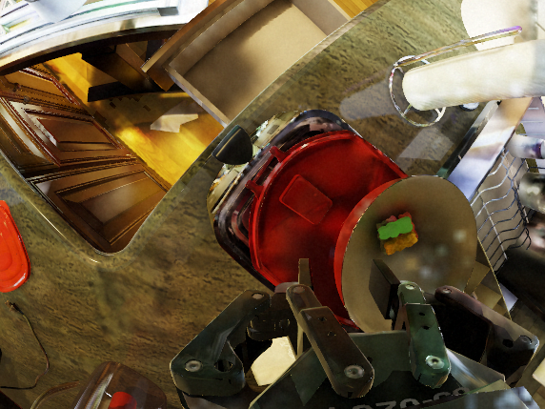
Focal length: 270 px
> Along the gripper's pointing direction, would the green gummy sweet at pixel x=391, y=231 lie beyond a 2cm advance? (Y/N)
Y.
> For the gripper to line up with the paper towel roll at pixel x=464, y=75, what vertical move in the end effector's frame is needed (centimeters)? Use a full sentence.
In the gripper frame, the vertical correction needed to align with the paper towel roll at pixel x=464, y=75 is 18.5cm up.
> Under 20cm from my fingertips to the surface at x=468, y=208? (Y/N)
Y.
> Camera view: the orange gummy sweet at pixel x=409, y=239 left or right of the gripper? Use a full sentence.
To line up with the orange gummy sweet at pixel x=409, y=239, the gripper must shift right.
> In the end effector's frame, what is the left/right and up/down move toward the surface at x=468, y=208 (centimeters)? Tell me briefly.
Shift 10.2cm right and 4.0cm up.
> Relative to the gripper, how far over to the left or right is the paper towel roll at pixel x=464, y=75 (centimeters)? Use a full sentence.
Taken left-right from the claw, the paper towel roll at pixel x=464, y=75 is located 18.1cm right.
